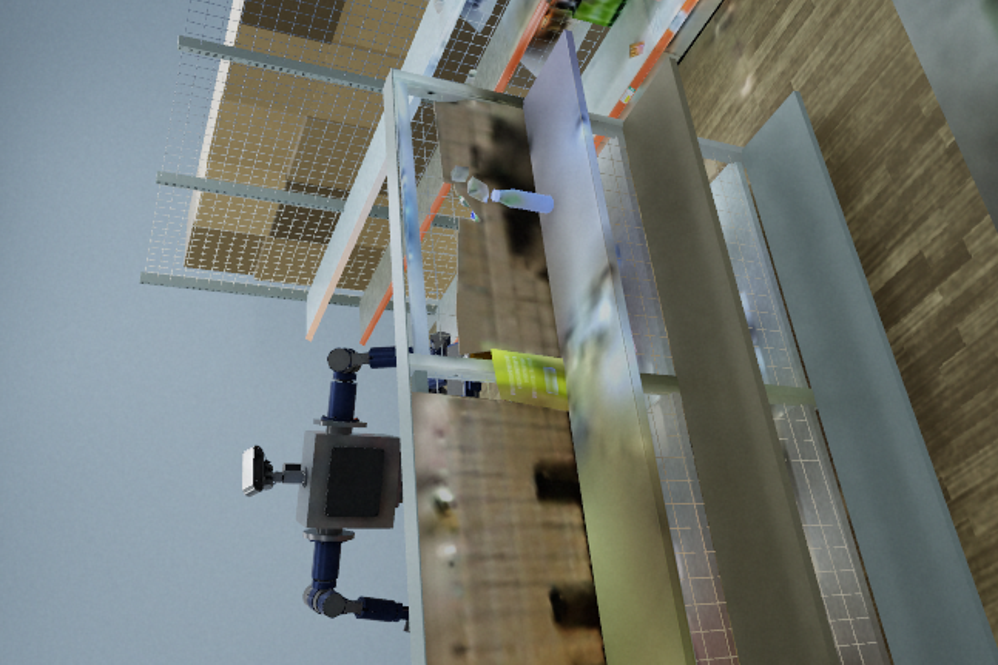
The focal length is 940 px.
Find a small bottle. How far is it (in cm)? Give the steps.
Location: (545, 201)
Edges: (500, 196), (553, 205)
Span in the image = sqrt((553 - 500)^2 + (205 - 196)^2) = 54 px
Real span: about 14.8 cm
Distance = focal length * real span / span in the image = 940 * 14.8 / 54 = 257.6 cm
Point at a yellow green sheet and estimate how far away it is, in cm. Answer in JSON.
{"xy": [517, 377], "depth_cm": 224.7}
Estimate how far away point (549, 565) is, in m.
2.072
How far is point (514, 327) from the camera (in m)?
2.373
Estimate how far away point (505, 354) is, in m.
2.266
